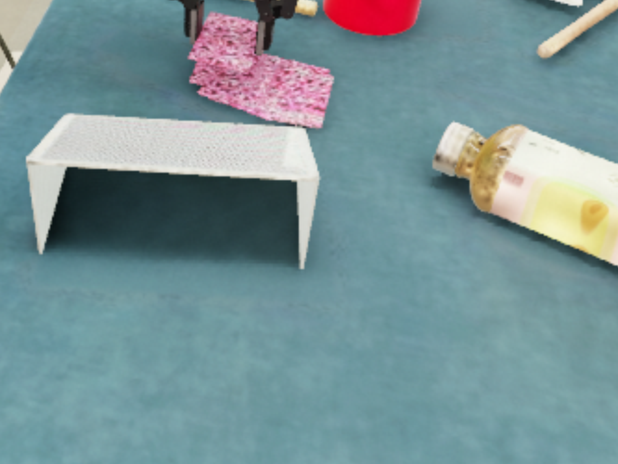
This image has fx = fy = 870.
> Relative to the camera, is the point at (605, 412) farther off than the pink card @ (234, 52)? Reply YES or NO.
NO
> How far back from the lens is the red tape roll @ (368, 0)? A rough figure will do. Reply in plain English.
Seen from the camera, the red tape roll @ (368, 0) lies at a depth of 35 in.
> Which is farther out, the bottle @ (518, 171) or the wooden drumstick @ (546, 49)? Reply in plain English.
Of the bottle @ (518, 171) and the wooden drumstick @ (546, 49), the camera is farther from the wooden drumstick.
